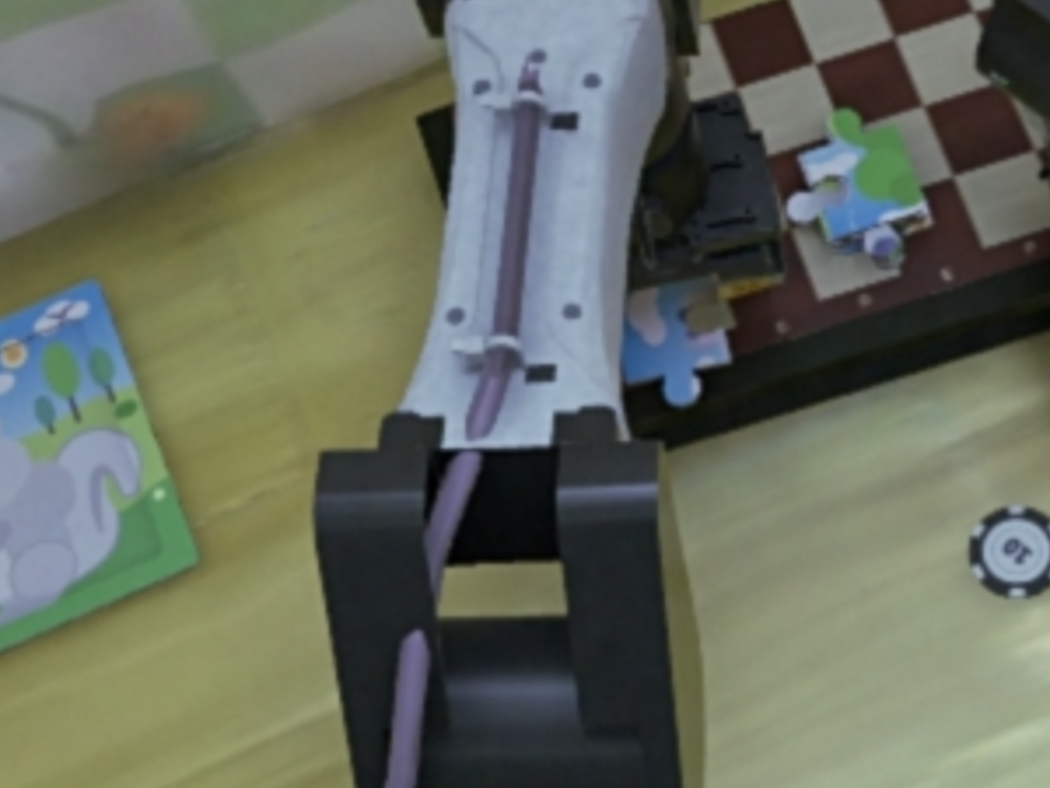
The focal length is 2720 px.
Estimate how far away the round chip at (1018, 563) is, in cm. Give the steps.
Physical span ≈ 4.0 cm
Edges: (1018, 505), (1018, 598)
Apparent span = 598 - 505 = 93 px
Depth = focal length · physical span / apparent span = 2720 · 4.0 / 93 = 117.0 cm
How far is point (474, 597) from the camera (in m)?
1.164
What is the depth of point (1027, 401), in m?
1.155
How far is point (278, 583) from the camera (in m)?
1.181
